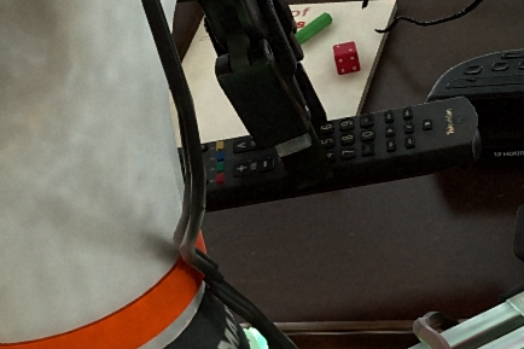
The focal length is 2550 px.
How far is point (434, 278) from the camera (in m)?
1.340
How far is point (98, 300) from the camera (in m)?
0.876
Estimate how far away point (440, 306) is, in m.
1.319
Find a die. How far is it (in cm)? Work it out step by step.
Location: (348, 60)
Edge pixels: (343, 43), (349, 73)
Apparent size = sqrt((349 - 343)^2 + (73 - 43)^2) = 31 px
Physical size ≈ 1.8 cm
Depth = focal length * physical size / apparent size = 2550 * 1.8 / 31 = 148.1 cm
